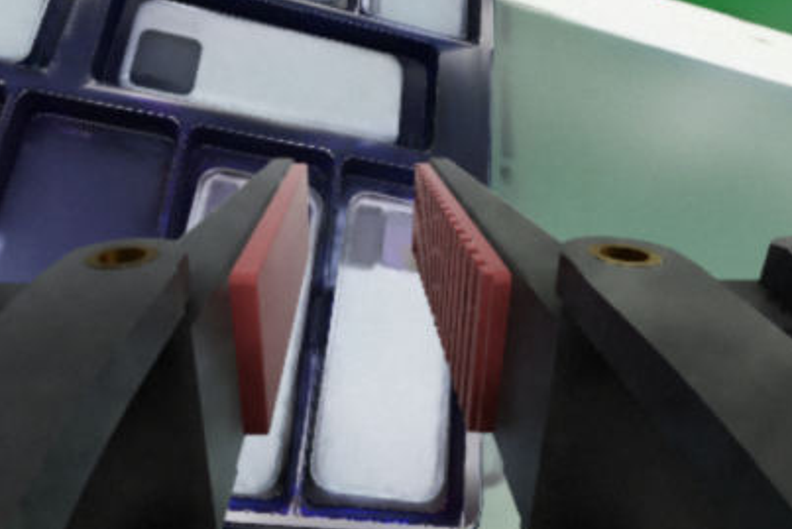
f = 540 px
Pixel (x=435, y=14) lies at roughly 295 millimetres from the camera.
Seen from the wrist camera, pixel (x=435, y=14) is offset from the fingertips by 44 millimetres right.
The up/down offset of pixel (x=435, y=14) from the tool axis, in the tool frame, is 56 millimetres up.
